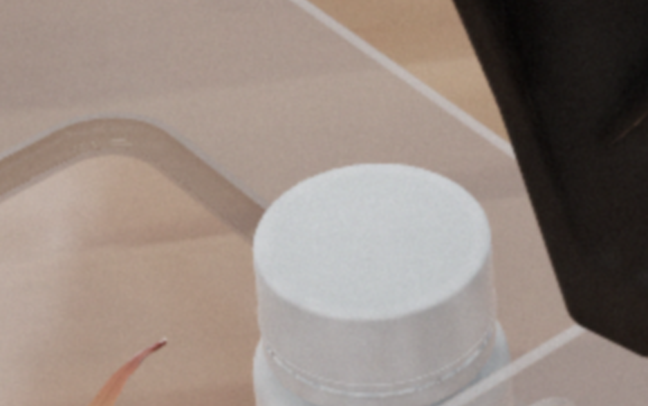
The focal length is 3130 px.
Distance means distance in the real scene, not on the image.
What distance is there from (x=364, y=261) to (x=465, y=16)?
0.500 feet

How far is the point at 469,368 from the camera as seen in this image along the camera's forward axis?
49.8 centimetres

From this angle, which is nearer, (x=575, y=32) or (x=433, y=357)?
(x=575, y=32)

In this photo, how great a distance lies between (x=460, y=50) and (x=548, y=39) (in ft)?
0.994

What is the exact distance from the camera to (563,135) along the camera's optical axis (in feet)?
1.187

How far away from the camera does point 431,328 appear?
48.7 centimetres

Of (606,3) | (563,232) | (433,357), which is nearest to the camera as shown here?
(606,3)

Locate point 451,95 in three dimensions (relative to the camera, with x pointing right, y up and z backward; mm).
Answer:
(26, 22, -644)

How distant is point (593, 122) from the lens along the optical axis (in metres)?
0.360

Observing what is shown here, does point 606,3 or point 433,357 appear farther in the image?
point 433,357

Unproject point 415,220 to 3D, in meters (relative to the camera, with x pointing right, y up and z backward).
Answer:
(0.015, -0.003, -0.499)

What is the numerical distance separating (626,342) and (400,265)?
11.1cm

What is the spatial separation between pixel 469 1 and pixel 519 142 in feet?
0.087

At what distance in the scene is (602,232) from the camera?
37.1cm

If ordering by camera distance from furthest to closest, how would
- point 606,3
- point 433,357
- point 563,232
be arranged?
point 433,357
point 563,232
point 606,3

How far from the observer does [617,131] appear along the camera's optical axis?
0.358 metres

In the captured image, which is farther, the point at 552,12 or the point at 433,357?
the point at 433,357

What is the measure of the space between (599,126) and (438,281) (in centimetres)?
13.1

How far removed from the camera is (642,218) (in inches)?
14.50

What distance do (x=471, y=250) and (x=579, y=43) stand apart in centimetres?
14.3

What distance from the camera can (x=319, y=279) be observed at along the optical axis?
0.490 m

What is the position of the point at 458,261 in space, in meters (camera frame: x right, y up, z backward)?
(0.021, -0.009, -0.491)

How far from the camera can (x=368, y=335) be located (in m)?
0.485
